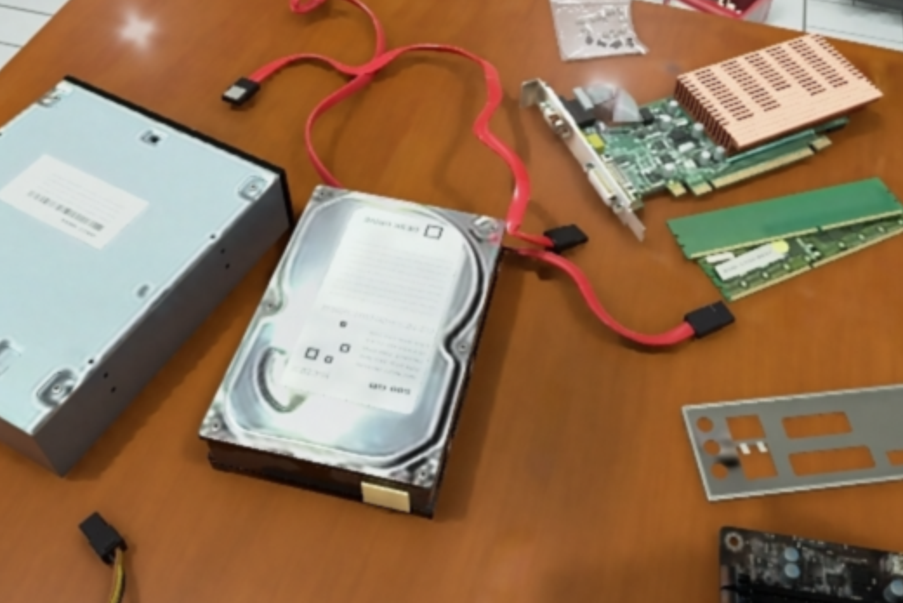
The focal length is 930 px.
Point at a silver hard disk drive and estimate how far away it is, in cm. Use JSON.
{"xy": [377, 402], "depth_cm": 39.5}
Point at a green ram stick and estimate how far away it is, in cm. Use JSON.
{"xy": [834, 245], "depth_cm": 50.7}
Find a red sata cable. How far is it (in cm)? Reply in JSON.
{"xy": [698, 320], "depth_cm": 46.3}
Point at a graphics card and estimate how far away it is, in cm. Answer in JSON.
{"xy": [714, 127], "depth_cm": 53.9}
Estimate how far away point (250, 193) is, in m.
0.464
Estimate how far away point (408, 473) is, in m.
0.377
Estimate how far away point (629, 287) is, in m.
0.485
